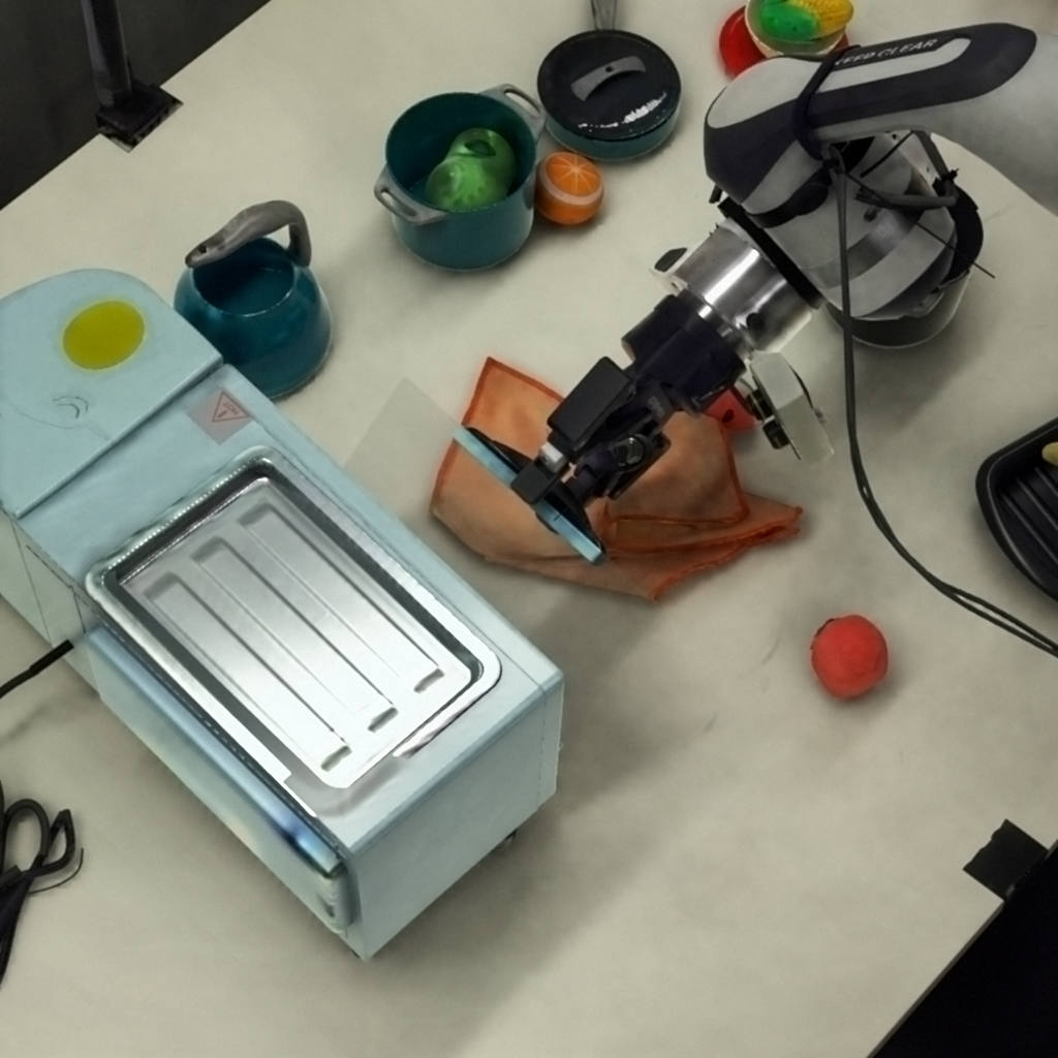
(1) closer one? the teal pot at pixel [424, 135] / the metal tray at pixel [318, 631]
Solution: metal tray
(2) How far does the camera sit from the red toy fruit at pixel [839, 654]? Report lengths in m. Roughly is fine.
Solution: 1.7
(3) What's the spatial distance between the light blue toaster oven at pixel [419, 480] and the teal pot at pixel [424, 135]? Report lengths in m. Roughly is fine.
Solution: 0.4
